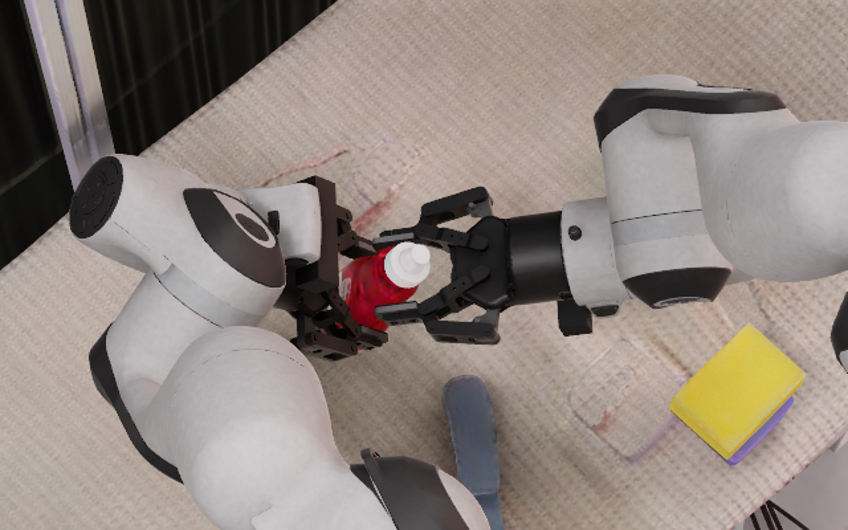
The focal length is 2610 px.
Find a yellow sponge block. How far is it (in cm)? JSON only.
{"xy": [755, 387], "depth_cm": 226.1}
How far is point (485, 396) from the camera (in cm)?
230.4
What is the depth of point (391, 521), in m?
1.661
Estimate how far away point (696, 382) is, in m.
2.261
